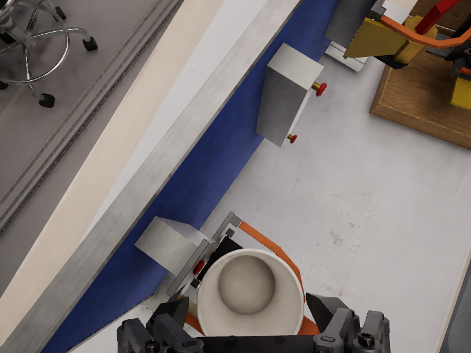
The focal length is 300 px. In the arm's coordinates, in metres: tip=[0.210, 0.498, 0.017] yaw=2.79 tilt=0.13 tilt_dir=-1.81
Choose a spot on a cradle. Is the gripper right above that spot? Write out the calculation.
Cradle: at (383, 41)
Where the gripper would land: (245, 284)
Gap right in the picture ~ 0.139 m
Gap up in the picture ~ 0.220 m
Picture right, in the arm's axes = (cos(yaw), sin(yaw)) = (cos(2.79), sin(2.79)) = (-0.939, 0.344)
Picture up, in the arm's axes = (-sin(yaw), cos(yaw)) = (-0.344, -0.939)
Move = gap right * picture right + gap up * picture up = 0.139 * (-0.939, 0.344) + 0.220 * (-0.344, -0.939) = (-0.206, -0.159) m
Goal = tip + move = (0.210, 0.498) + (-0.206, -0.159) = (0.004, 0.339) m
Length of the move = sqrt((-0.206)**2 + (-0.159)**2) = 0.260 m
Lined up (within 0.02 m)? 0.260 >= 0.02, so no
